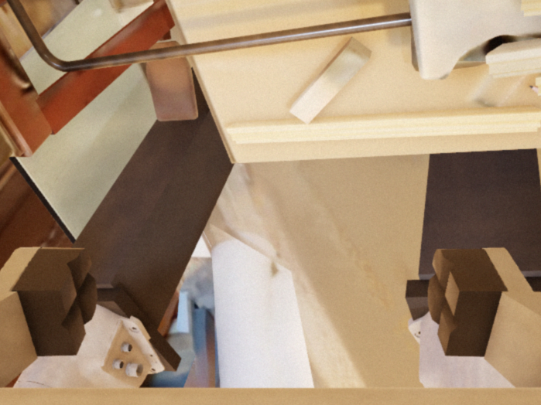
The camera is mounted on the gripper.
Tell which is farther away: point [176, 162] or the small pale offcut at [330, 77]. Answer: point [176, 162]
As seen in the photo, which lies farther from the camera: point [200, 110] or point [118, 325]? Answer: point [200, 110]
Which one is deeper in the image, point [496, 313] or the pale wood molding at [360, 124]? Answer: pale wood molding at [360, 124]
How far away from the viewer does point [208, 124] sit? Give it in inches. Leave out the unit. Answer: 45.2
